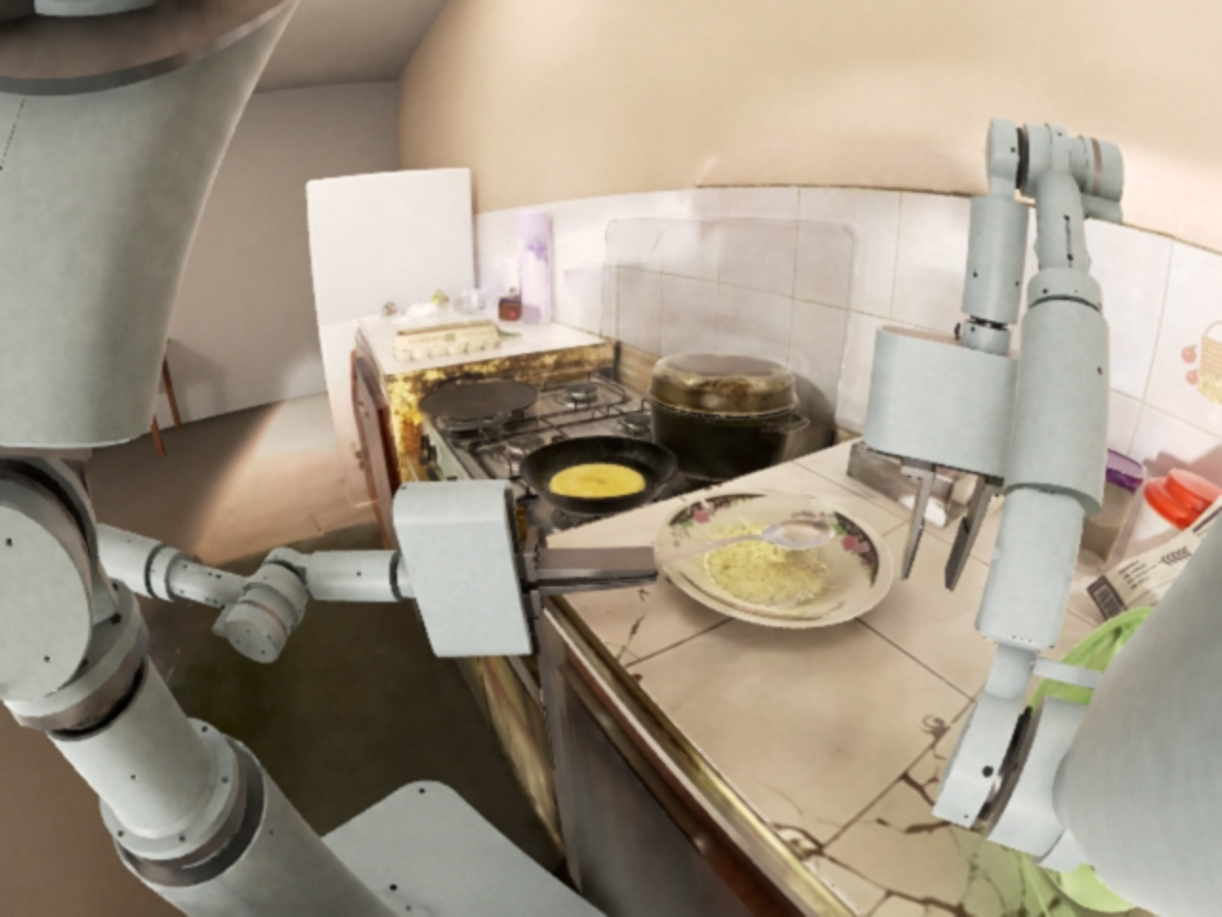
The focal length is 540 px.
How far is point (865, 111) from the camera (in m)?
0.65
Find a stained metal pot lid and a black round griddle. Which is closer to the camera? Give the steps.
Stained metal pot lid: pixel (736, 375), depth: about 77.0 cm
Black round griddle: pixel (510, 394), depth: about 120.8 cm
Compare the depths: 77.0 < 120.8
Closer to the camera: stained metal pot lid
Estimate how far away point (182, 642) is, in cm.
144.0
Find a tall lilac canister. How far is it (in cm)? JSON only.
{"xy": [533, 274], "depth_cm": 164.3}
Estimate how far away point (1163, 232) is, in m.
0.34
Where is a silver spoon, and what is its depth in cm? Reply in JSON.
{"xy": [818, 532], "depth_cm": 46.7}
